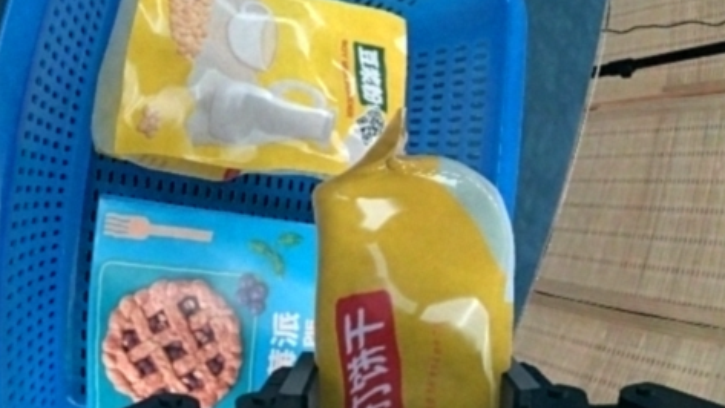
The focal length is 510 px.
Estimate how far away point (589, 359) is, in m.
0.895
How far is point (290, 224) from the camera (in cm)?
26.1
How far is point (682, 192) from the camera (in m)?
0.920
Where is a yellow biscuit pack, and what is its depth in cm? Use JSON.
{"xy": [396, 318], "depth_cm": 11.0}
